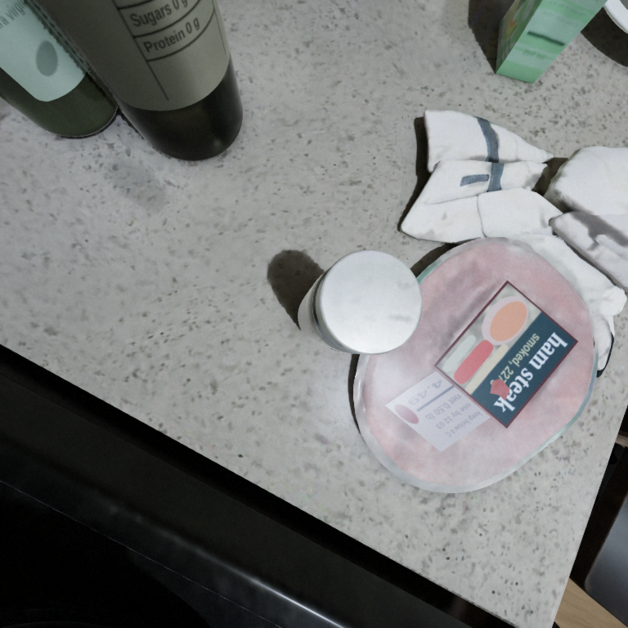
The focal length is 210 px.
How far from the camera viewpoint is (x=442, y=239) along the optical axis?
18.6cm

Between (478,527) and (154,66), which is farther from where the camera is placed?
(478,527)

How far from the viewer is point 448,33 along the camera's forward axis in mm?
213

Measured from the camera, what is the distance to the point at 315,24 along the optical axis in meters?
0.20

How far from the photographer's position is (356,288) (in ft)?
0.25

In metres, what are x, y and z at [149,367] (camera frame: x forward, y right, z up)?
(0.165, -0.132, -0.043)

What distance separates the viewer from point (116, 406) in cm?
16.1

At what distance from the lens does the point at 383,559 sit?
0.17m

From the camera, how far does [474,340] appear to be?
168 millimetres

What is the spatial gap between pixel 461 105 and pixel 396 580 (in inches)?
16.76

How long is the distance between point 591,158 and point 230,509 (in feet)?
1.28

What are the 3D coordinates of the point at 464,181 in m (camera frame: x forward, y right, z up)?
(0.178, 0.130, 0.114)

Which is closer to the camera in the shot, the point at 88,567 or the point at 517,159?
the point at 88,567

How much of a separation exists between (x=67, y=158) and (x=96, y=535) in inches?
10.83

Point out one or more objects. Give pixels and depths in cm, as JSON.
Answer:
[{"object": "pink meat package", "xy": [513, 373], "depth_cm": 16.8}, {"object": "white cloth towel", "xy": [449, 208], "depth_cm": 18.3}]

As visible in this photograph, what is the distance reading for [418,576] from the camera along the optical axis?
0.572 ft

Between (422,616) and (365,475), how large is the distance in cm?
8.2

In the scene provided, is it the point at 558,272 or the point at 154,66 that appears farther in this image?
the point at 558,272
